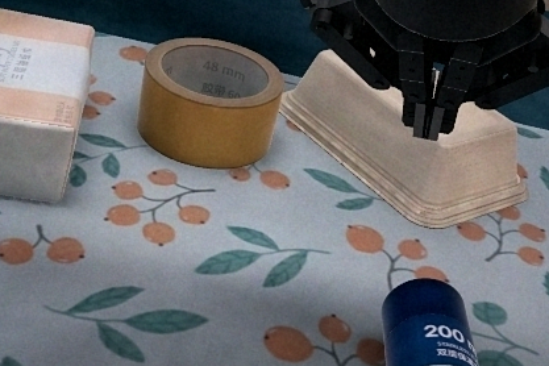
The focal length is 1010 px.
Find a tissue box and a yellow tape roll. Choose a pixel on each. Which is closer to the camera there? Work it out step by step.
Tissue box: pixel (37, 94), depth: about 61.4 cm
Yellow tape roll: pixel (203, 79), depth: about 74.9 cm
Comparison: 61.4 < 74.9
Closer to the camera: tissue box
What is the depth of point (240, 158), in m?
0.69
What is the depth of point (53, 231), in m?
0.60
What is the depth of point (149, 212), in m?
0.63
